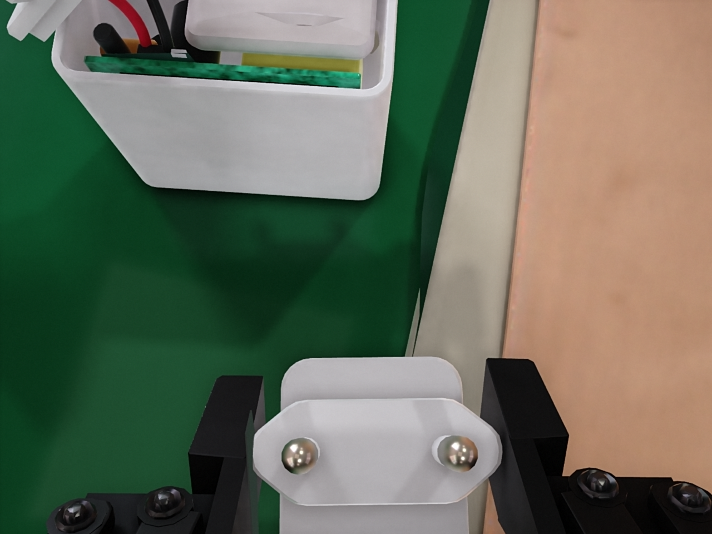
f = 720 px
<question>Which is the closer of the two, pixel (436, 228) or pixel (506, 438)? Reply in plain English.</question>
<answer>Of pixel (436, 228) and pixel (506, 438), the shallower in depth is pixel (506, 438).</answer>
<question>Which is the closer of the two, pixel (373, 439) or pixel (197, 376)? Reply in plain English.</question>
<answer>Of pixel (373, 439) and pixel (197, 376), the shallower in depth is pixel (373, 439).</answer>
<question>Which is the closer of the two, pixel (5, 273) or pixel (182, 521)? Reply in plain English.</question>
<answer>Of pixel (5, 273) and pixel (182, 521), the shallower in depth is pixel (182, 521).</answer>
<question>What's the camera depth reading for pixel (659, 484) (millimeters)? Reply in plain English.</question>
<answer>Looking through the camera, pixel (659, 484) is about 87 mm away.</answer>
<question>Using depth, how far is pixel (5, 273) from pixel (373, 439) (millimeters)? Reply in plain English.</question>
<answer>The distance separating pixel (5, 273) and pixel (373, 439) is roughly 117 mm.</answer>
